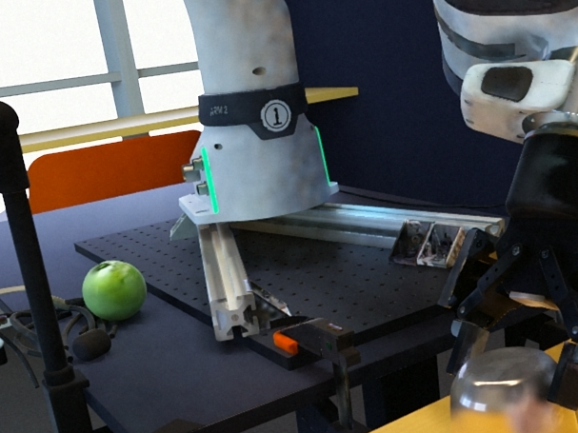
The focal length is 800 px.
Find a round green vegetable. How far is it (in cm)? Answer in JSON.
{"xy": [111, 288], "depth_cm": 80.8}
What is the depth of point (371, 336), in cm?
71.8
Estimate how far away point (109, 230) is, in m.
1.258
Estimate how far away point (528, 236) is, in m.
0.526
